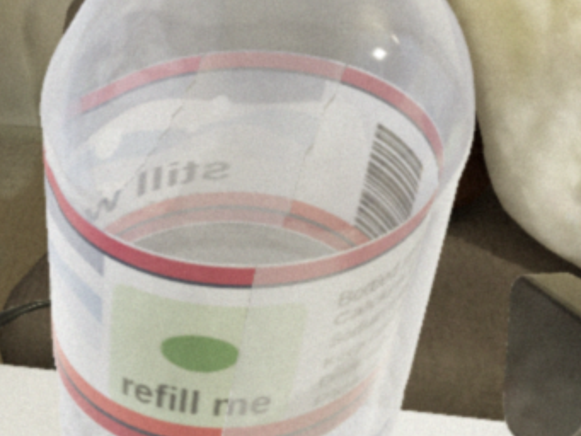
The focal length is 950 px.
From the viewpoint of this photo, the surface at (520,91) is 31.6 inches away.
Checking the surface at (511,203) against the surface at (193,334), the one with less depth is the surface at (193,334).
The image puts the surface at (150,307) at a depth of 4.9 inches.
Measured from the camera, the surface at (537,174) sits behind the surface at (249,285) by 27.2 inches.
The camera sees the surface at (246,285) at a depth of 4.8 inches.
